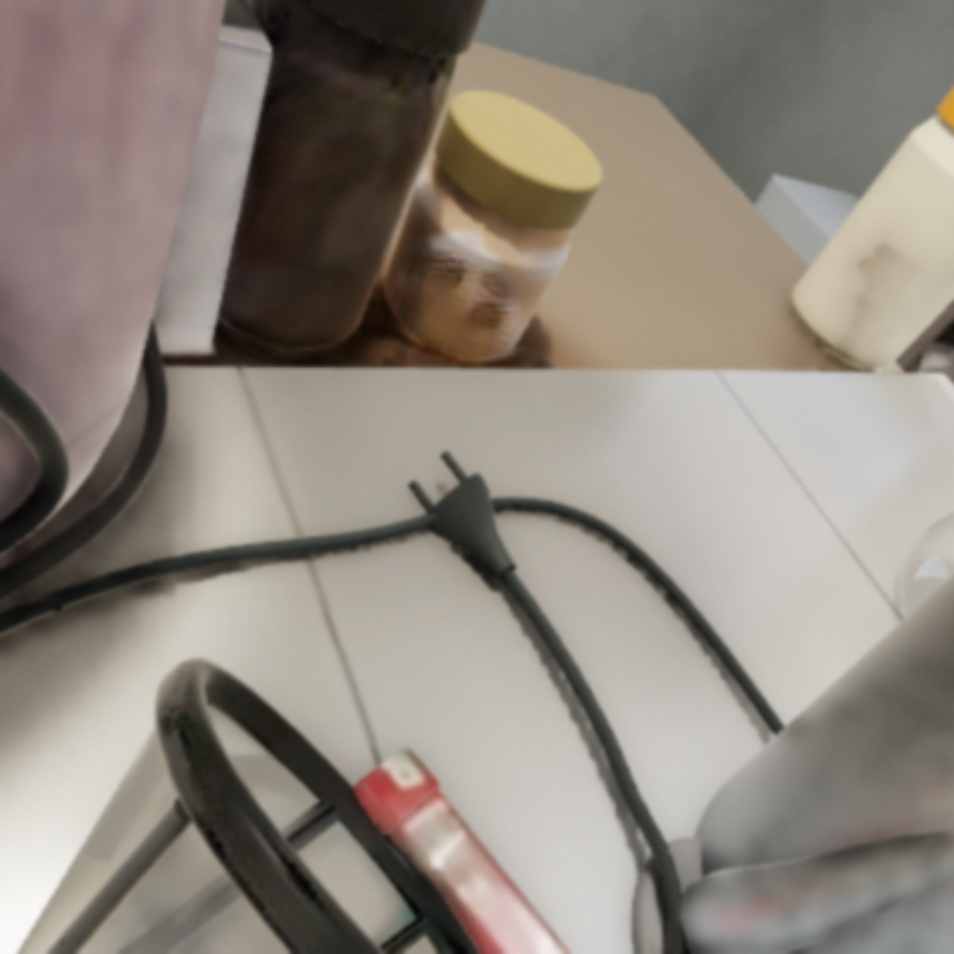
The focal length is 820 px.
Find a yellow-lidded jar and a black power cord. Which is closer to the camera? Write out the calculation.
Yellow-lidded jar: at (463, 251), depth ≈ 39.0 cm
Black power cord: at (480, 540), depth ≈ 33.2 cm
Depths: 33.2 < 39.0
Answer: black power cord
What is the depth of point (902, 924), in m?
0.19
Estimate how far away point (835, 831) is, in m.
0.21
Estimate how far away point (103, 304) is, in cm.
20.5
